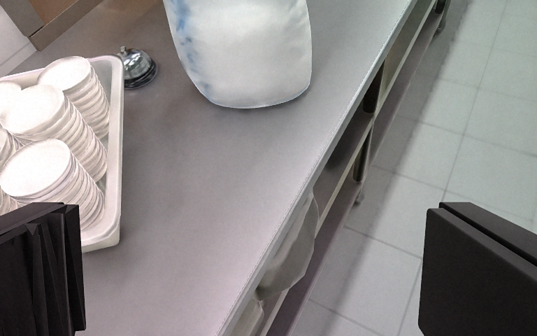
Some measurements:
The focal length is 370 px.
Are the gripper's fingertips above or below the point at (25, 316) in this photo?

In the photo, the gripper's fingertips are above the point at (25, 316).

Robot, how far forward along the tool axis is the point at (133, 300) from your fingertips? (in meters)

0.35 meters or so.

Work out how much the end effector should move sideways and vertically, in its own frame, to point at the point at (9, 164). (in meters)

Go 0.27 meters left and 0.03 meters down.

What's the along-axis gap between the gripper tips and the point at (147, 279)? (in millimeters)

363 millimeters or so.

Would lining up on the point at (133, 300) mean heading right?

Nope.

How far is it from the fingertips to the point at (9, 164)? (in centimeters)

I estimate 42 centimeters.

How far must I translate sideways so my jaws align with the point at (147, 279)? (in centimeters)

That's 15 centimeters left.

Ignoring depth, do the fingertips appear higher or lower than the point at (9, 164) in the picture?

In the picture, the fingertips appear lower than the point at (9, 164).

